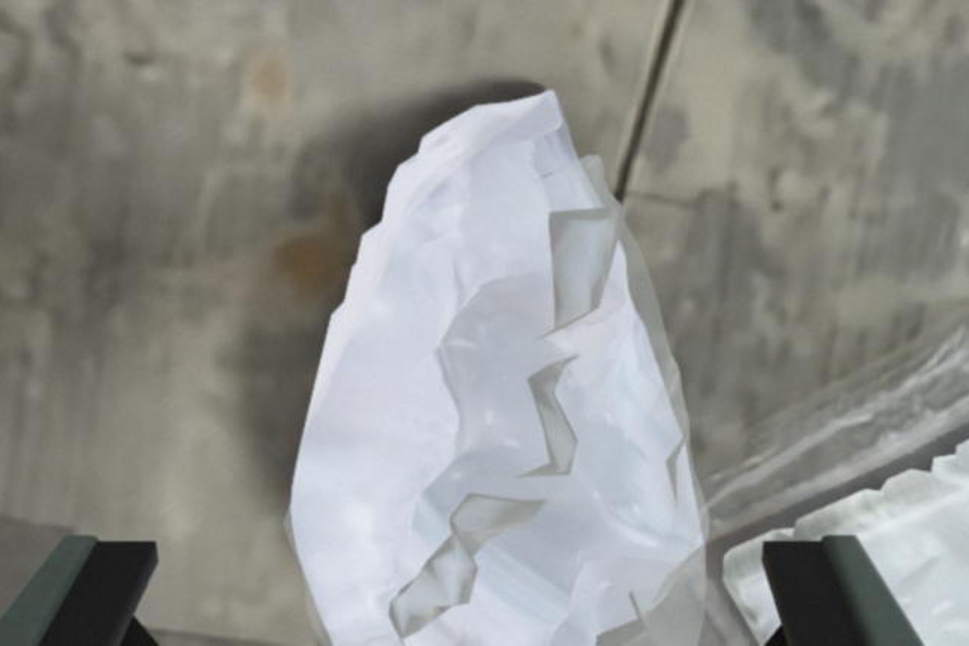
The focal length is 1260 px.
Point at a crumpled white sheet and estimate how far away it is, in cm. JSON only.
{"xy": [480, 485], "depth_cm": 27.5}
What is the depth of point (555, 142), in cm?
33.2
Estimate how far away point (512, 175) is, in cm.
30.6
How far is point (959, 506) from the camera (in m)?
0.392
